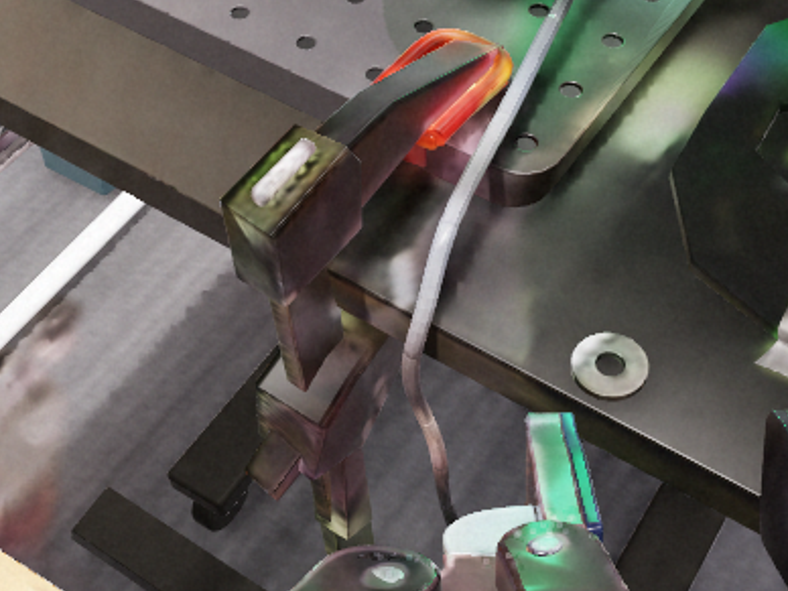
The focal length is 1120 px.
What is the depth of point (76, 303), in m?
1.35
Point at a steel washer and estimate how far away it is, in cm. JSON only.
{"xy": [581, 364], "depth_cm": 28.3}
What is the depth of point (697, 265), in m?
0.30
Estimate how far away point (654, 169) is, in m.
0.33
